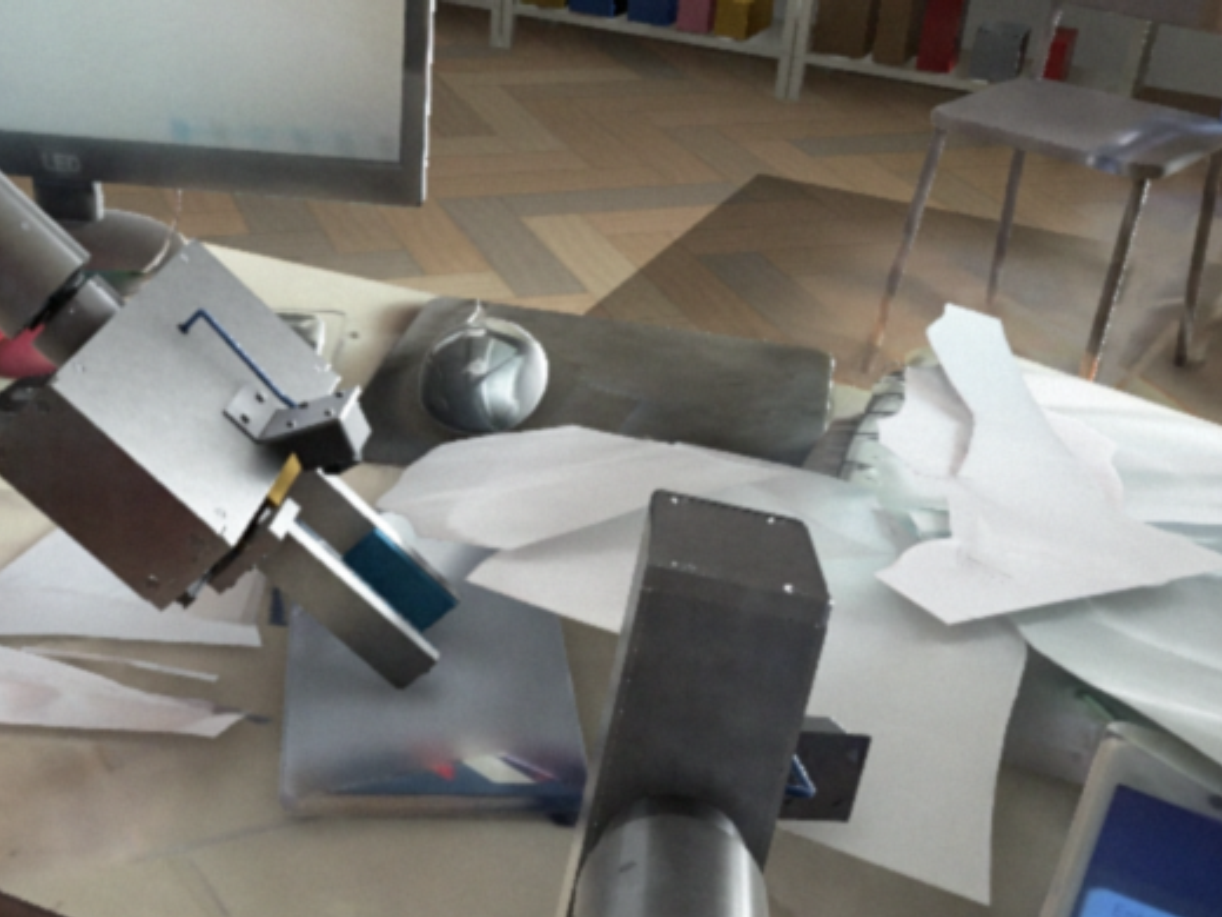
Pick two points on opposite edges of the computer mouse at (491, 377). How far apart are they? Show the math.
True span ~ 6.7 cm
Endpoints: (420, 368), (544, 385)
Span in the image = sqrt((544 - 420)**2 + (385 - 368)**2) = 125 px
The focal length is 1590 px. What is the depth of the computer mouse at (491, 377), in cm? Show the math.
Distance = focal length * true span / span in the image = 1590 * 6.7 / 125 = 85.2 cm
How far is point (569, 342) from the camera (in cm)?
94.0
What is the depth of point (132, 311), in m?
0.59
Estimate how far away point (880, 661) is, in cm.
55.7
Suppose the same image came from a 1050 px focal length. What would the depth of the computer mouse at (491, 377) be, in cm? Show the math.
Distance = focal length * true span / span in the image = 1050 * 6.7 / 125 = 56.3 cm
